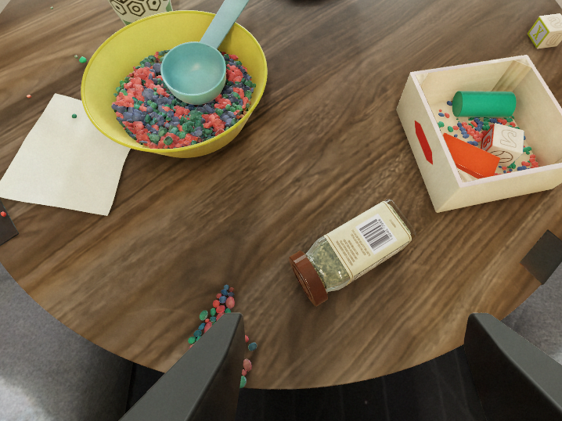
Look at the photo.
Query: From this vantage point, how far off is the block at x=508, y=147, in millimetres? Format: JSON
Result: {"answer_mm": 334}
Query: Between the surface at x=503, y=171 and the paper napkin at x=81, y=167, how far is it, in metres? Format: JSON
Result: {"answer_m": 0.442}
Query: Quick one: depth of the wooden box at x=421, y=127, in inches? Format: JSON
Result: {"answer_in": 13.5}
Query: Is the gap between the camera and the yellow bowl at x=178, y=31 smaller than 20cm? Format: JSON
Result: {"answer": false}
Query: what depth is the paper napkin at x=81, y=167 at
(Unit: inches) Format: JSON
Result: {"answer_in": 15.4}
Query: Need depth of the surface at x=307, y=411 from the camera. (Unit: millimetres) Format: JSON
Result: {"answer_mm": 1236}
